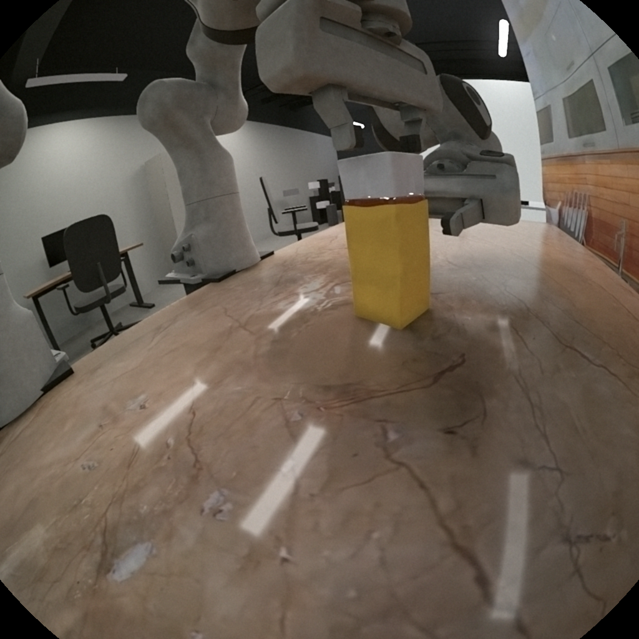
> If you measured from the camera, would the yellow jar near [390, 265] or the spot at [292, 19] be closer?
spot at [292, 19]
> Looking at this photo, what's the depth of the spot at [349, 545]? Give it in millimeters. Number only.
89
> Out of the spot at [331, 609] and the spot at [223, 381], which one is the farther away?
spot at [223, 381]
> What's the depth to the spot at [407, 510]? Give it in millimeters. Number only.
99
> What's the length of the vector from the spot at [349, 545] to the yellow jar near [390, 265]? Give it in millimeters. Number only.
190
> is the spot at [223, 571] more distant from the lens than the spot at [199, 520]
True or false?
False.
